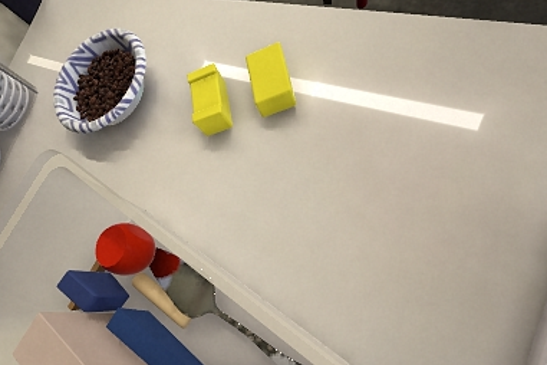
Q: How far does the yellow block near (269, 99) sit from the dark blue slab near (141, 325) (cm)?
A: 25.7 centimetres
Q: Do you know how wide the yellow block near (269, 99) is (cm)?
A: 4.0 centimetres
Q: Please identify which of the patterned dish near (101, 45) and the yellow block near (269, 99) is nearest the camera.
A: The yellow block
